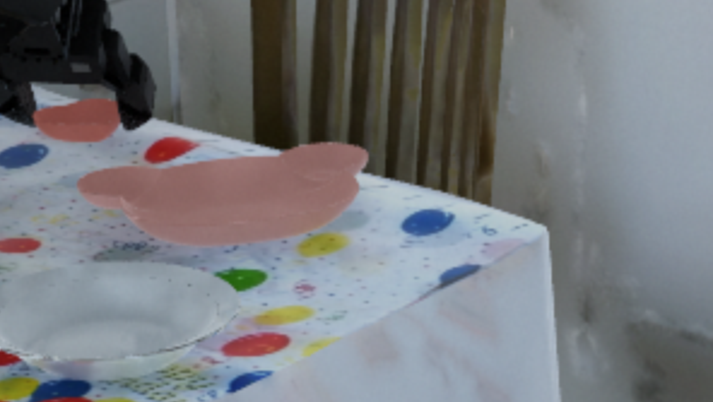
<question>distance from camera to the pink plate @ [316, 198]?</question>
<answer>Approx. 324 centimetres.</answer>
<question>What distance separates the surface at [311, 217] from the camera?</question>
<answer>Approx. 315 centimetres.</answer>
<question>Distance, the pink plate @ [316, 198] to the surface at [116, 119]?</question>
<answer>Approx. 17 centimetres.</answer>
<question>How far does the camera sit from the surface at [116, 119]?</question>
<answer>Approx. 323 centimetres.</answer>
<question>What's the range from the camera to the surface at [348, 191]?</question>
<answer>Approx. 322 centimetres.</answer>
